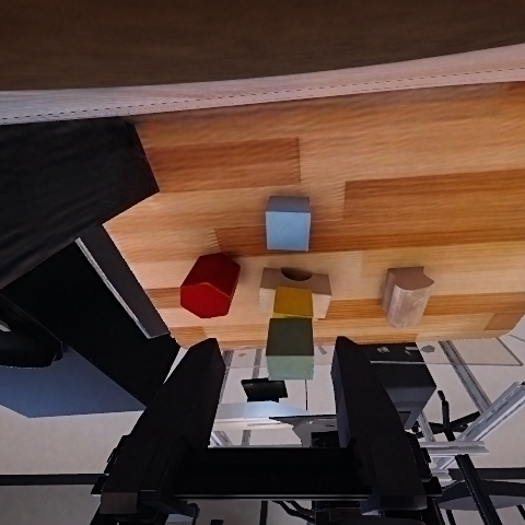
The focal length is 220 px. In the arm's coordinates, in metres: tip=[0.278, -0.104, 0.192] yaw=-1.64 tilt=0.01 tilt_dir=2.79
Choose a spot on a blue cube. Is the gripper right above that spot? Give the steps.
Blue cube: at (282, 236)
Spot straight below the gripper: (286, 241)
Gap right in the picture: about 0.000 m
Gap up in the picture: about 0.021 m
Picture right, in the arm's axes = (cos(yaw), sin(yaw)) = (cos(-1.64), sin(-1.64)) = (-0.069, -0.998)
Picture up, in the arm's axes = (-sin(yaw), cos(yaw)) = (0.998, -0.069)
Move = gap right * picture right + gap up * picture up = 0.000 * (-0.069, -0.998) + 0.021 * (0.998, -0.069) = (0.021, -0.001) m
Goal = tip + move = (0.278, -0.104) + (0.021, -0.001) = (0.299, -0.105) m
Length of the move = sqrt(0.021^2 + (-0.001)^2) = 0.021 m
Lined up (within 0.02 m)? 0.021 >= 0.02, so no
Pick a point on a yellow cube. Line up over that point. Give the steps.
Yellow cube: at (287, 306)
Spot straight below the gripper: (286, 241)
Gap right in the picture: about 0.002 m
Gap up in the picture: about -0.026 m
Picture right, in the arm's axes = (cos(yaw), sin(yaw)) = (cos(-1.64), sin(-1.64)) = (-0.069, -0.998)
Picture up, in the arm's axes = (-sin(yaw), cos(yaw)) = (0.998, -0.069)
Move = gap right * picture right + gap up * picture up = 0.002 * (-0.069, -0.998) + (-0.026) * (0.998, -0.069) = (-0.026, 0.000) m
Goal = tip + move = (0.278, -0.104) + (-0.026, 0.000) = (0.252, -0.104) m
Length of the move = sqrt((-0.026)^2 + 0.000^2) = 0.026 m
Lined up to begin with (within 0.02 m)? 0.026 >= 0.02, so no
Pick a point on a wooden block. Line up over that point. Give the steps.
Wooden block: at (401, 293)
Spot straight below the gripper: (286, 241)
Gap right in the picture: about 0.097 m
Gap up in the picture: about -0.033 m
Picture right, in the arm's axes = (cos(yaw), sin(yaw)) = (cos(-1.64), sin(-1.64)) = (-0.069, -0.998)
Picture up, in the arm's axes = (-sin(yaw), cos(yaw)) = (0.998, -0.069)
Move = gap right * picture right + gap up * picture up = 0.097 * (-0.069, -0.998) + (-0.033) * (0.998, -0.069) = (-0.040, -0.095) m
Goal = tip + move = (0.278, -0.104) + (-0.040, -0.095) = (0.238, -0.199) m
Length of the move = sqrt((-0.040)^2 + (-0.095)^2) = 0.103 m
Lined up to begin with (within 0.02 m)? 0.103 >= 0.02, so no
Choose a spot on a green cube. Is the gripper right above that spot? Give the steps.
Green cube: at (299, 341)
Spot straight below the gripper: (286, 241)
Gap right in the picture: about 0.011 m
Gap up in the picture: about -0.028 m
Picture right, in the arm's axes = (cos(yaw), sin(yaw)) = (cos(-1.64), sin(-1.64)) = (-0.069, -0.998)
Picture up, in the arm's axes = (-sin(yaw), cos(yaw)) = (0.998, -0.069)
Move = gap right * picture right + gap up * picture up = 0.011 * (-0.069, -0.998) + (-0.028) * (0.998, -0.069) = (-0.029, -0.009) m
Goal = tip + move = (0.278, -0.104) + (-0.029, -0.009) = (0.249, -0.113) m
Length of the move = sqrt((-0.029)^2 + (-0.009)^2) = 0.030 m
Lined up (within 0.02 m)? 0.030 >= 0.02, so no
